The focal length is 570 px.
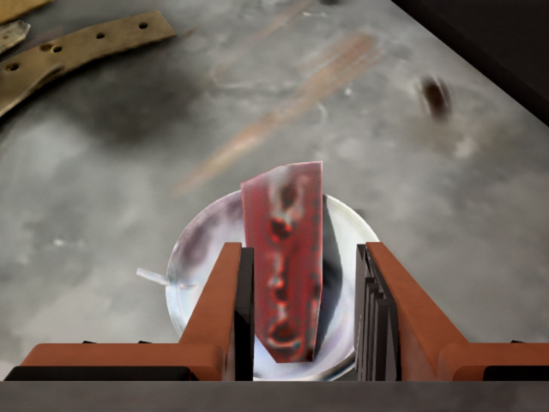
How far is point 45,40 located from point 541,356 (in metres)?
0.346

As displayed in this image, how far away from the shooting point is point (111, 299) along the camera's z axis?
259 mm

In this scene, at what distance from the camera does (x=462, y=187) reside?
11.51 inches

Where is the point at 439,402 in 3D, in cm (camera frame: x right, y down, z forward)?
(1.8, 2.1, 6.2)

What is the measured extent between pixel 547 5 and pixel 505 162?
0.116 metres

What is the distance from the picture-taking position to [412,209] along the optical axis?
0.285 meters

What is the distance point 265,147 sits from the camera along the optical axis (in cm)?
30.6

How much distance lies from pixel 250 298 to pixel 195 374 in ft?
0.119

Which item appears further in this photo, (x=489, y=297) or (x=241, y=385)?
(x=489, y=297)

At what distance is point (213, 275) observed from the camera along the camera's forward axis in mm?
118

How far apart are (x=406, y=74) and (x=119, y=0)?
18.9cm

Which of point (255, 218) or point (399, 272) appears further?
point (255, 218)

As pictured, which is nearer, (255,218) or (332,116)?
(255,218)

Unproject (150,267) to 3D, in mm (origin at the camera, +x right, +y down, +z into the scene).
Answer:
(-58, 29, 267)

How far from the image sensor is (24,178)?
29.4 cm

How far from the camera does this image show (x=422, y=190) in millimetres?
291

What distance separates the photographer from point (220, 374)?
0.245 feet
